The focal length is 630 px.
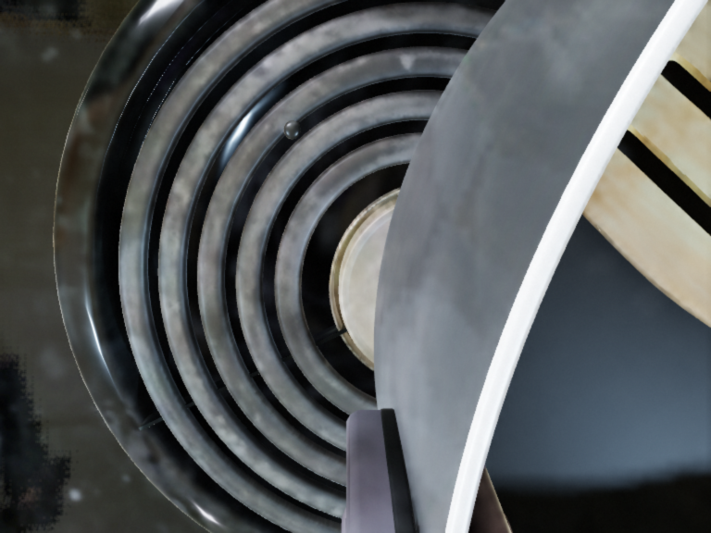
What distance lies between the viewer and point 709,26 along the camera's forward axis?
11.2cm

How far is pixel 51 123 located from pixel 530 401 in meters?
0.16

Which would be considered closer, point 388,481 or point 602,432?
point 388,481

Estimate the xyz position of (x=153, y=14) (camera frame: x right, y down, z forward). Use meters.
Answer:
(-0.059, -0.073, 0.181)

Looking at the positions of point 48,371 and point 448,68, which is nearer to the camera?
point 448,68

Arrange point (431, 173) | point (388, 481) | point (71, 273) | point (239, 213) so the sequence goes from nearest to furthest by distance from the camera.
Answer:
point (388, 481) → point (431, 173) → point (71, 273) → point (239, 213)

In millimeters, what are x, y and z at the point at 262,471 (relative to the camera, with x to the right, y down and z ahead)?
(-30, 67, 204)

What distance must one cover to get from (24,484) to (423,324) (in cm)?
20.5

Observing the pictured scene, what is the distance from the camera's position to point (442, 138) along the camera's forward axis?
0.307 ft

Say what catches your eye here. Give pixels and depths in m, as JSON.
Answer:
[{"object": "stove burner coil", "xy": [363, 234], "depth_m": 0.185}]

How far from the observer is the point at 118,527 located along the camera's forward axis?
222 millimetres

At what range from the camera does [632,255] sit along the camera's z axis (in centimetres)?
11.2

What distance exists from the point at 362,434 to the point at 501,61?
5.0 cm

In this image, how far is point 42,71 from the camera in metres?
0.19

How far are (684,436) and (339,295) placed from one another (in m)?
0.10

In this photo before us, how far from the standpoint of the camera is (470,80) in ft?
0.30

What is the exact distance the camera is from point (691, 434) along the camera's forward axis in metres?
0.14

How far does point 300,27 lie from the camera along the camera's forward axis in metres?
0.21
